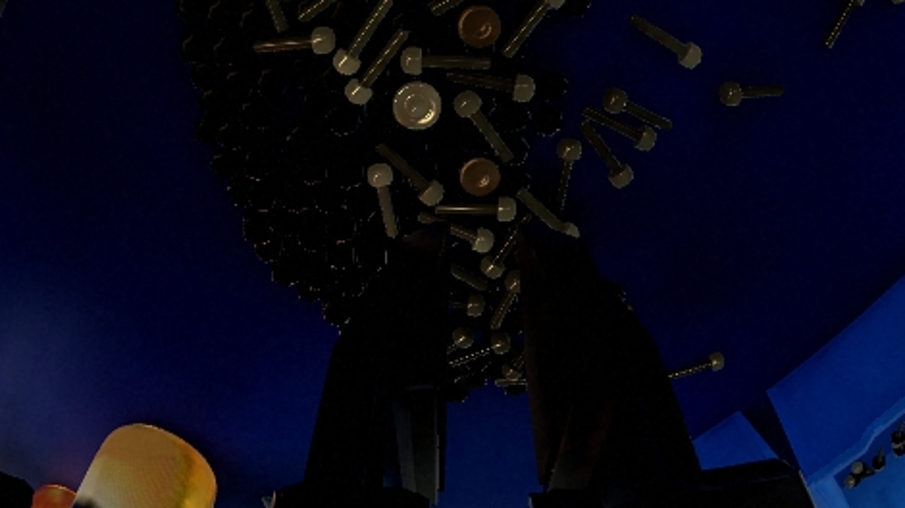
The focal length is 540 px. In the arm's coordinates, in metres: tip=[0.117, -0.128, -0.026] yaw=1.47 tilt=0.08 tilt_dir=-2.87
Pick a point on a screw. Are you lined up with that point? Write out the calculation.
Screw: pixel (518, 93)
Where the gripper would land: (474, 187)
Offset right in the image ≈ 0.010 m
Offset up in the image ≈ 0.025 m
Image right, in the arm's axes = (cos(yaw), sin(yaw)) = (cos(1.47), sin(1.47)) = (0.101, 0.995)
Image up, in the arm's axes = (-sin(yaw), cos(yaw)) = (-0.995, 0.101)
Move = offset right × image right + offset up × image up = 0.010 × (0.101, 0.995) + 0.025 × (-0.995, 0.101) = (-0.024, 0.012) m
Goal = tip + move = (0.117, -0.128) + (-0.024, 0.012) = (0.093, -0.116) m
Length of the move = √((-0.024)² + 0.012²) = 0.027 m
Lined up (within 0.02 m)? 0.027 ≥ 0.02, so no
